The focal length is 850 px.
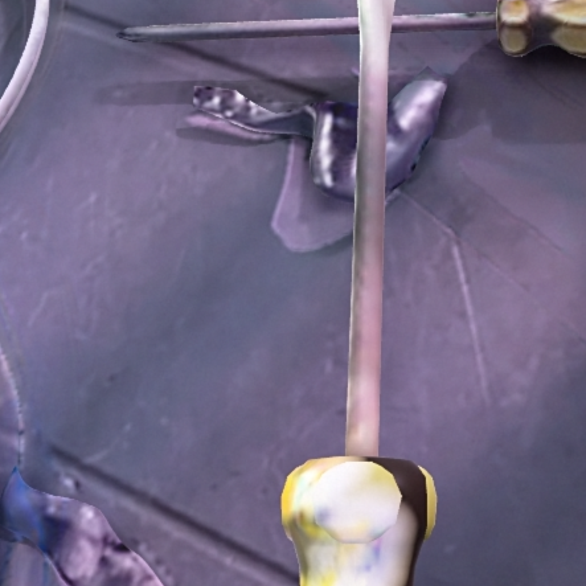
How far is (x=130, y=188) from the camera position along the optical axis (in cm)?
21.9

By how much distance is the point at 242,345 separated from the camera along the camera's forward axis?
0.655ft

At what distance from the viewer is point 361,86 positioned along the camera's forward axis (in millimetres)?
101

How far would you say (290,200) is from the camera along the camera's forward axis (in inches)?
8.09

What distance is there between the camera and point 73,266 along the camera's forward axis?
8.57 inches

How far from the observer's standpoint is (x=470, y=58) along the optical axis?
7.93 inches

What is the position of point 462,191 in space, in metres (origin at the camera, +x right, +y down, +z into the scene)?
(0.040, -0.024, 0.193)

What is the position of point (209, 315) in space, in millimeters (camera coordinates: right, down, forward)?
(-18, 5, 204)

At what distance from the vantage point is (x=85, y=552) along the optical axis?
0.196m

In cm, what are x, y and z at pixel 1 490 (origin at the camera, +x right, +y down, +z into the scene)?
(-6.3, 4.3, 20.8)

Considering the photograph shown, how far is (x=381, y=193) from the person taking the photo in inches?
3.84

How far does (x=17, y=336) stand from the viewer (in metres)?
0.217
